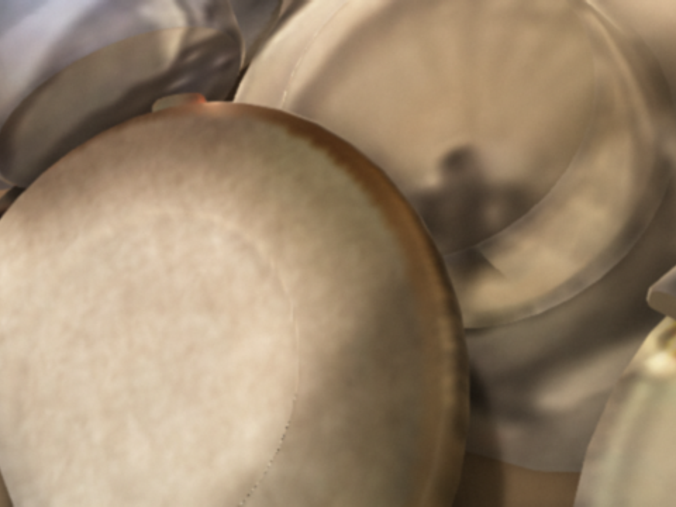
The surface at (566, 299) sits 0.16m from the camera.
The surface at (90, 45) lies at a distance from the surface at (566, 299) of about 0.11m.
The distance from the camera to the surface at (141, 255) is 0.18m.
The depth at the surface at (90, 45) is 0.20m.
Judging by eye, the surface at (172, 310) is 0.17m from the camera.
